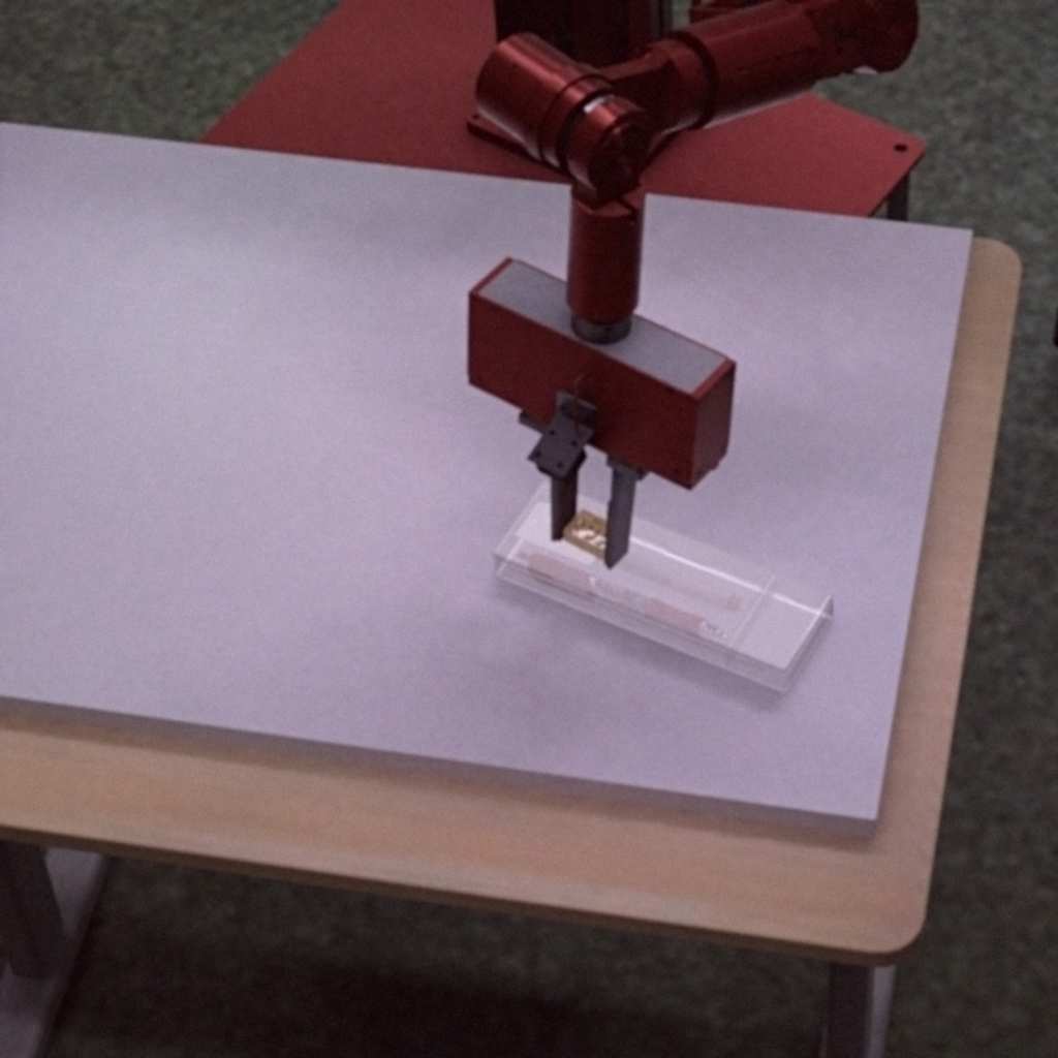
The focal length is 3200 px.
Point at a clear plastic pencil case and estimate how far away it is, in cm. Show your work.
Position in the image: (745, 641)
Endpoints: (511, 524), (816, 646)
Apparent size = sqrt((816 - 511)**2 + (646 - 524)**2) = 328 px
True size ~ 21.2 cm
Depth = focal length * true size / apparent size = 3200 * 21.2 / 328 = 206.8 cm
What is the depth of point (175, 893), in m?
2.706
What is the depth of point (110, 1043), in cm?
261.6
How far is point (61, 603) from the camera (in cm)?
205.7
